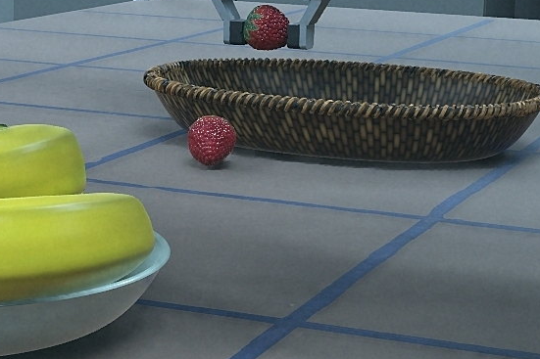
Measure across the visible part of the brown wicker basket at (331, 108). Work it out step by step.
True size ≈ 25.6 cm
Edges: (157, 97), (532, 122)
Size in the image = √((532 − 157)² + (122 − 97)²) = 376 px
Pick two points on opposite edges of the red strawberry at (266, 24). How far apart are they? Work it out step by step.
True size ≈ 3.2 cm
Edges: (265, 49), (268, 5)
Size in the image = √((268 − 265)² + (49 − 5)²) = 44 px
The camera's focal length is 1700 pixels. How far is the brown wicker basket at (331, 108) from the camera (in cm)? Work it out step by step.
Depth = focal length × true size / size in the image = 1700 × 25.6 / 376 = 115.7 cm
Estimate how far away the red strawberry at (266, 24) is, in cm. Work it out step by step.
Depth = focal length × true size / size in the image = 1700 × 3.2 / 44 = 123.6 cm
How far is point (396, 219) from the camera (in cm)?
96.0
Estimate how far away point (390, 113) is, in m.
1.089
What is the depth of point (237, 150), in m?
1.167
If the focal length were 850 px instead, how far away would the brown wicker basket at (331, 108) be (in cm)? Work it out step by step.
Depth = focal length × true size / size in the image = 850 × 25.6 / 376 = 57.9 cm
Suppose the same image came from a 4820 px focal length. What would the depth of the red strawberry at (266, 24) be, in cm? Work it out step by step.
Depth = focal length × true size / size in the image = 4820 × 3.2 / 44 = 350.5 cm
